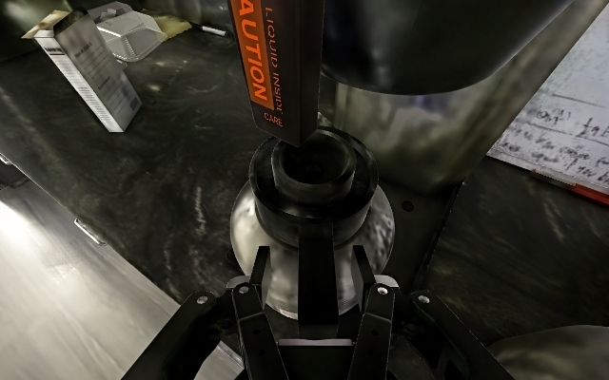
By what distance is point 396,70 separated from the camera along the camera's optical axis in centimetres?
10.4

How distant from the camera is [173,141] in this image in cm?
46.7

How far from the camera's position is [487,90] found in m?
0.233

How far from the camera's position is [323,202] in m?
0.177

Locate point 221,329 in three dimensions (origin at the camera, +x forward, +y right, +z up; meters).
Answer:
(0.121, -0.040, -0.068)

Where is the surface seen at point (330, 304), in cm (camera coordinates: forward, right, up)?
(13.8, 1.4, -6.4)

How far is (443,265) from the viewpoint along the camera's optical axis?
32.5 centimetres

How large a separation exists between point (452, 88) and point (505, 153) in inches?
16.33

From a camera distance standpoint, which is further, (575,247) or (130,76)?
(130,76)

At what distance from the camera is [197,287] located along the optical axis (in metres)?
0.309

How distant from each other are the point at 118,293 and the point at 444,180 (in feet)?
4.546

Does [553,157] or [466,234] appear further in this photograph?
[553,157]

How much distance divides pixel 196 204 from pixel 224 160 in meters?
0.097

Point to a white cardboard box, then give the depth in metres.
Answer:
(108, 100), 0.443 metres

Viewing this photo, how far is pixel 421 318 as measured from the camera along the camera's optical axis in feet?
0.383

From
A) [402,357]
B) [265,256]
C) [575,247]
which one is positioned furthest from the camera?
[575,247]

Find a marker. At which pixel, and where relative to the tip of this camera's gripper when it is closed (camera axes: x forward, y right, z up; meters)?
(542, 177), offset (0.227, 0.379, 0.067)

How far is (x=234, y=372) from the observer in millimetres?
955

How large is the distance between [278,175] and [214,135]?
35.3cm
